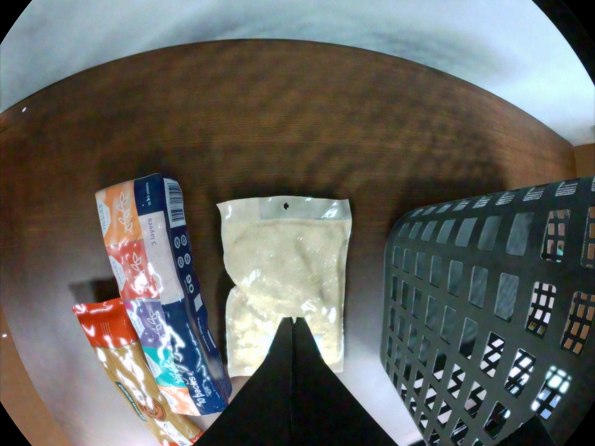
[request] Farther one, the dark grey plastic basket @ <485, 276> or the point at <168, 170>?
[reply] The dark grey plastic basket @ <485, 276>
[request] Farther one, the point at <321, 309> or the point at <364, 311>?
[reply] The point at <364, 311>
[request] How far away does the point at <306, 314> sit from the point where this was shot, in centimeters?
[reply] ~24.2 cm
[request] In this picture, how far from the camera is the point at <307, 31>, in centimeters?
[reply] ~22.8 cm
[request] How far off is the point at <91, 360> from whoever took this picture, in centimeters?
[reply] ~21.5 cm
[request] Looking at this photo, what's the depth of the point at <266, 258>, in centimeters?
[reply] ~22.9 cm
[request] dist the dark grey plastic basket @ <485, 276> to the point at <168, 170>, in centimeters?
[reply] ~45.3 cm
